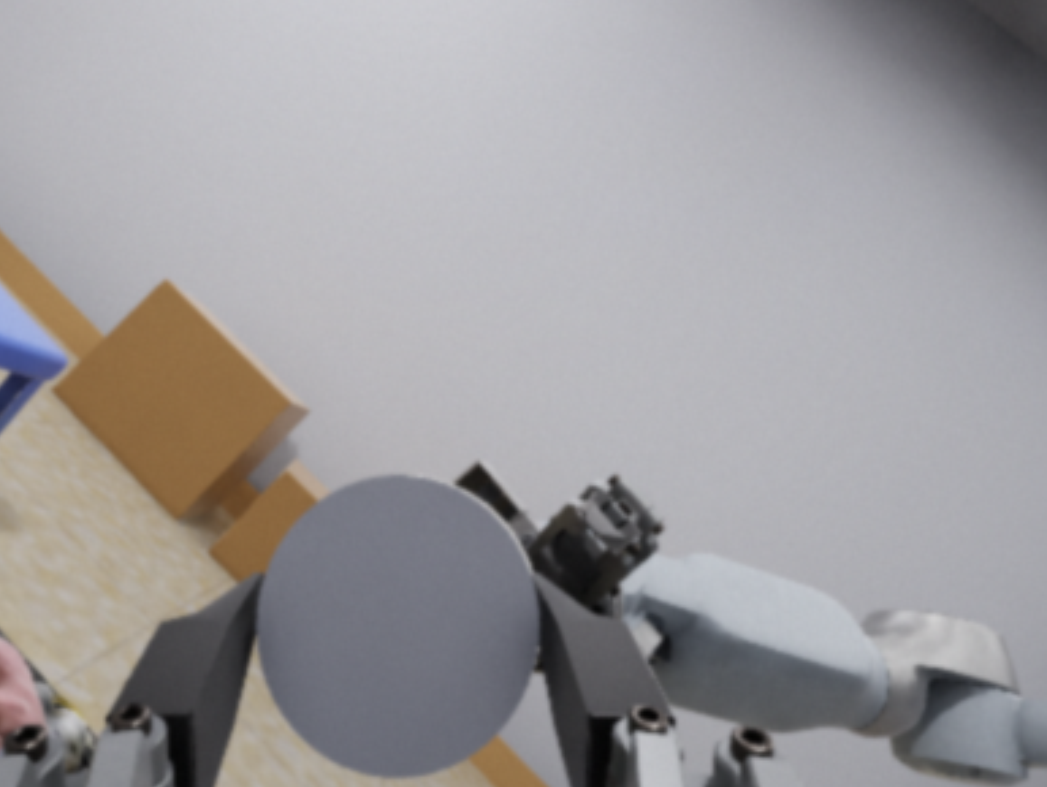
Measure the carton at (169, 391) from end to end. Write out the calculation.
True size: about 49.3 cm
Opposite edges: (111, 333), (249, 472)
Apparent size = sqrt((249 - 111)^2 + (472 - 333)^2) = 196 px
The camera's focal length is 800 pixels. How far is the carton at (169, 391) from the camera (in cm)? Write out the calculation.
Depth = focal length * true size / apparent size = 800 * 49.3 / 196 = 201.2 cm
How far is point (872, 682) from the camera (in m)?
0.547
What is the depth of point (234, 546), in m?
1.841
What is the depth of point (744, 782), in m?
0.096
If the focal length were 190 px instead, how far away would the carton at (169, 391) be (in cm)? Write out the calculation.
Depth = focal length * true size / apparent size = 190 * 49.3 / 196 = 47.8 cm
